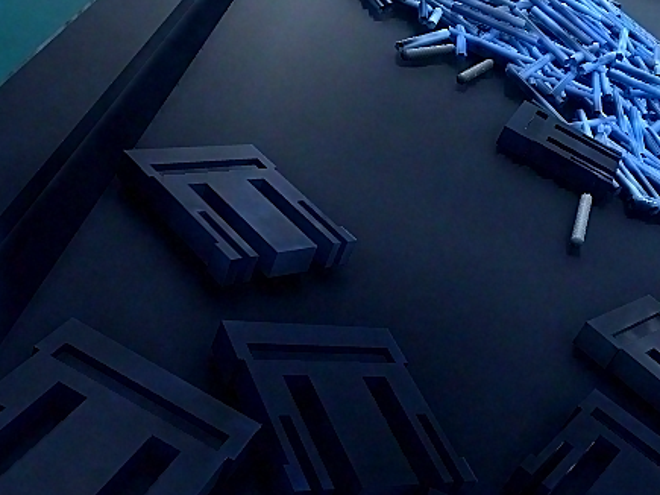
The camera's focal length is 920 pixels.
Which is closer to the camera if you compare the spot at pixel (175,2) and the spot at pixel (539,160)?
spot at pixel (175,2)
How far into the scene is the spot at pixel (587,422), counting from the camera? (Unit: centimetres) Digits only.
9.4
What distance is the spot at pixel (437,69) from the camera at? (Unit: centimetres) Digits only.
18.4
From where the camera stands, is the spot at pixel (155,38) or the spot at pixel (346,114) closer?
spot at pixel (155,38)
How far is the spot at pixel (243,134) from me, looking through this camera? (Unit: centimetres) Digits only.
12.9
What is the Euclidean distance between the spot at pixel (346,114) and the spot at pixel (243,134)? (Unit: centimetres) Digits only.
2.5
I'm wondering how far the spot at pixel (155,38) is from the spot at pixel (437,69). (Unit: centimetres) Digits only.
8.2
